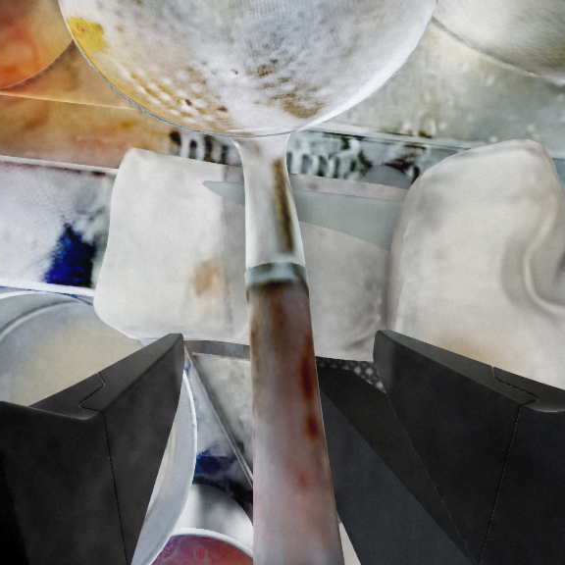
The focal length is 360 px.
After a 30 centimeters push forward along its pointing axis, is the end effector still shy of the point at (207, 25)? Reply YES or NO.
NO

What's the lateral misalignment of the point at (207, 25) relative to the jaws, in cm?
Compared with the fingertips, the point at (207, 25) sits off to the side by 3.7 centimeters left.

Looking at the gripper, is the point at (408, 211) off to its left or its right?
Relative to my fingers, the point at (408, 211) is on my right.

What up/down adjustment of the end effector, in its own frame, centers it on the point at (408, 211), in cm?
The up/down move of the end effector in its own frame that lines it up with the point at (408, 211) is 3.4 centimeters up.

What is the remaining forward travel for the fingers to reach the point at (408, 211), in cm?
The approach depth from the fingertips to the point at (408, 211) is about 7.7 centimeters.

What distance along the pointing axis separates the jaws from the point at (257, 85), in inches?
Along where the gripper points, the separation between its tips and the point at (257, 85) is 7.4 inches.

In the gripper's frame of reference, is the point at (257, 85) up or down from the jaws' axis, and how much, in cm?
The up/down move of the end effector in its own frame that lines it up with the point at (257, 85) is 11.1 centimeters up.

